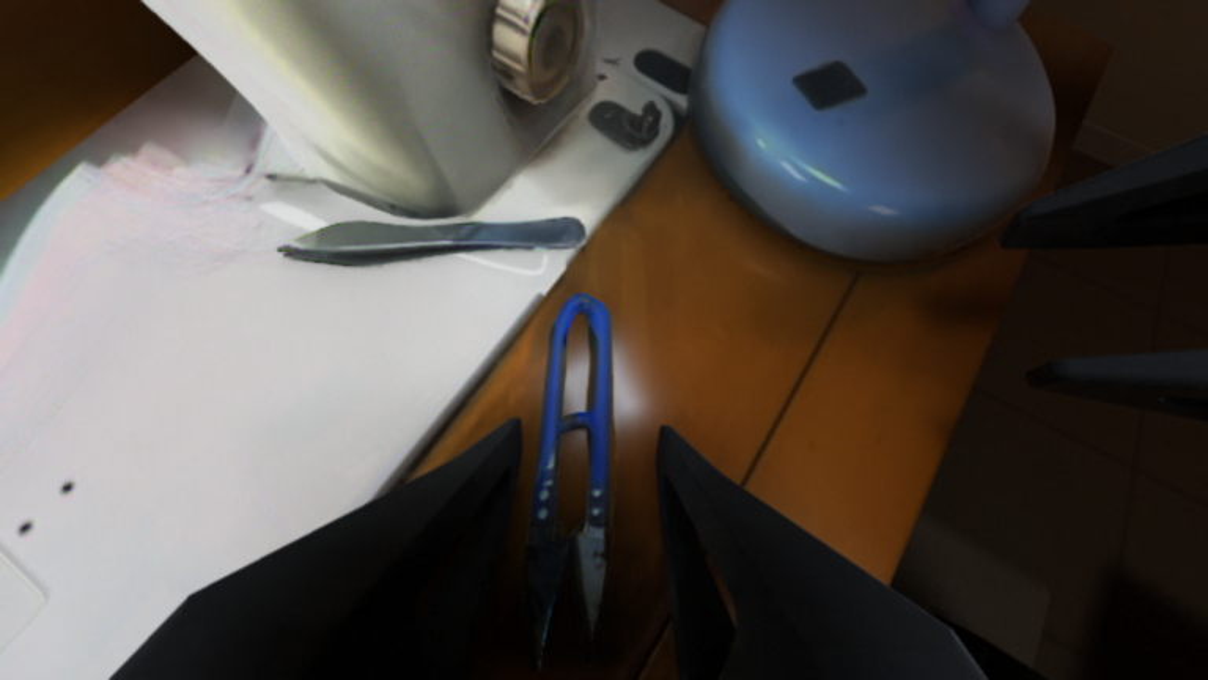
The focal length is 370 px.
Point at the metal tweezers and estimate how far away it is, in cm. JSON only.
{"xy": [551, 235], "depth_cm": 13.2}
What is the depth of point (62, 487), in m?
0.11
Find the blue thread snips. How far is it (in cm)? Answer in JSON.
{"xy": [590, 567], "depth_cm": 11.0}
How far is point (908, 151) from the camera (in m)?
0.12
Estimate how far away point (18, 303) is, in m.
0.12
